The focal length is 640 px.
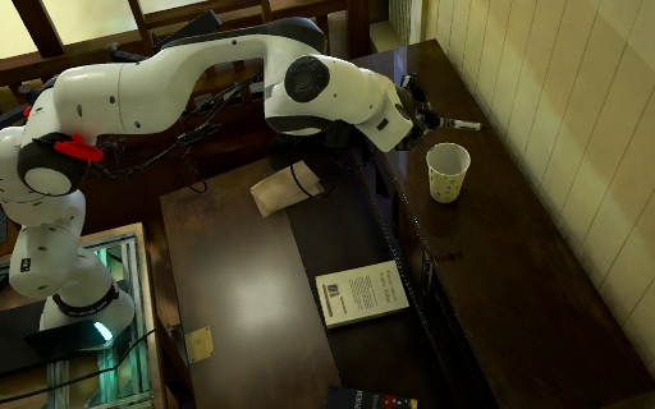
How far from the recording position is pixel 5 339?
1.533 metres

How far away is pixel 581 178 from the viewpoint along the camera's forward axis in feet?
3.978

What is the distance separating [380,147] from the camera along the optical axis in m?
0.990

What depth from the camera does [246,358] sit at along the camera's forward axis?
1483 mm

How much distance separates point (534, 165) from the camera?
1390 millimetres

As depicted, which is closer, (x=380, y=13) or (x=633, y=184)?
(x=633, y=184)

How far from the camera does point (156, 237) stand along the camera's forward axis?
268.8 cm

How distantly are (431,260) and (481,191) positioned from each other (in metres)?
0.208

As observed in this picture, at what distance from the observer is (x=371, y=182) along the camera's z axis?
1.731m

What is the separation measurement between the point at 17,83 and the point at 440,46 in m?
1.325

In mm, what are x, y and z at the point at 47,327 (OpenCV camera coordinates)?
(-647, 286, 1470)

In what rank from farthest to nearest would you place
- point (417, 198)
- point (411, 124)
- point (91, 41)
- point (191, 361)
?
point (91, 41), point (191, 361), point (417, 198), point (411, 124)

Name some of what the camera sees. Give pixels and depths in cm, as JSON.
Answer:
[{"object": "white patterned paper cup", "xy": [452, 170], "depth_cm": 136.8}]

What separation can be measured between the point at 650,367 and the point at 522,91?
1.957ft

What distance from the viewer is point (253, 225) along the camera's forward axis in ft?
5.555

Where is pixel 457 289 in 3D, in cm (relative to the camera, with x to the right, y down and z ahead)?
(25.3, 16.6, 123.8)

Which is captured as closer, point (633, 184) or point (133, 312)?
point (633, 184)

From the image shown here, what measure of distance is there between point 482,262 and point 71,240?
2.702ft
